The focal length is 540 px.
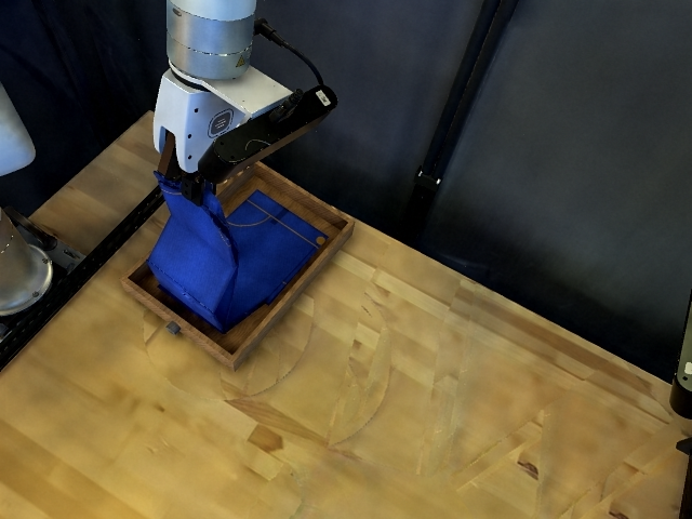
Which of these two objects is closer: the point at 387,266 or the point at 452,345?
the point at 452,345

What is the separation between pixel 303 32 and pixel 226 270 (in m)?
0.48

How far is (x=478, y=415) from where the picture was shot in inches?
31.22

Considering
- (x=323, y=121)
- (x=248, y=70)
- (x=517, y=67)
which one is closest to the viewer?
(x=248, y=70)

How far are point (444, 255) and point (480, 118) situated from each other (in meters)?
0.41

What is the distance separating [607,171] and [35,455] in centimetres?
93.3

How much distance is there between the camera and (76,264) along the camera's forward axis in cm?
83.6

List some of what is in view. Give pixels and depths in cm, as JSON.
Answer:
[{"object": "box", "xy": [155, 300], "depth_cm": 78.5}, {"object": "denim trousers", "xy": [200, 264], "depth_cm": 73.4}]

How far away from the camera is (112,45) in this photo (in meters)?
1.20

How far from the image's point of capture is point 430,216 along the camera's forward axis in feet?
3.87

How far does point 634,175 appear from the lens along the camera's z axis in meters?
0.85

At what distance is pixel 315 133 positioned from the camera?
1.13 metres

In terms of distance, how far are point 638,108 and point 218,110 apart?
0.60 metres

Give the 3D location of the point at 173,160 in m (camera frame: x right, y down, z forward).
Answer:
(-0.181, -0.104, 0.567)

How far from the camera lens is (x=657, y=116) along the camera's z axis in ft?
2.52

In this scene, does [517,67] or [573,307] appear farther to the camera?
[573,307]

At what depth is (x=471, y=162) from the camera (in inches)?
39.57

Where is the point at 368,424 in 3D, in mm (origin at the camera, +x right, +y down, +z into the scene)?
(32, 235, 768)
